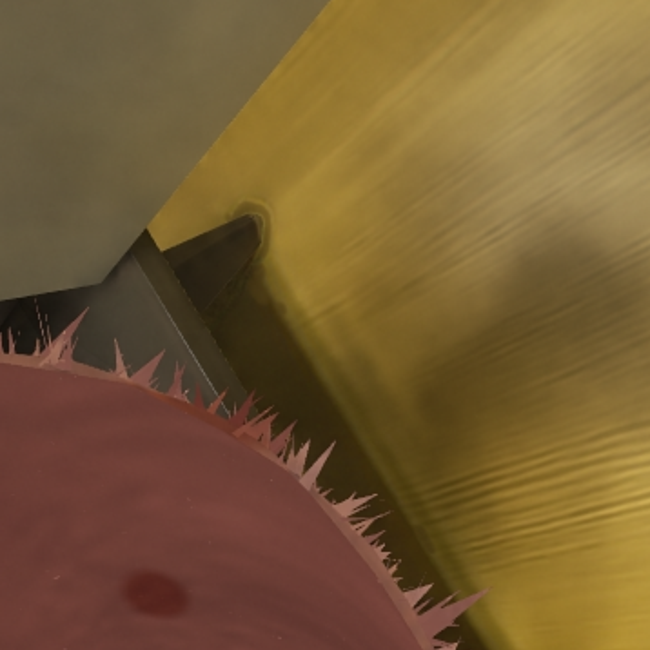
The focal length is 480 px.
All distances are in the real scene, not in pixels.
distance the point at 238,260 to the point at 235,307 = 5.4 cm
Euclidean the point at 563,57–the point at 641,129 = 4.3 cm
camera distance difference the point at 525,418 vs the point at 641,129 = 4.1 cm
the point at 474,425 z-depth = 26.7 cm
3D dist the point at 474,425 to the point at 561,365 = 5.3 cm
farther target (the point at 563,57, the point at 238,260) = the point at 238,260
the point at 235,307 camera distance = 32.0 cm
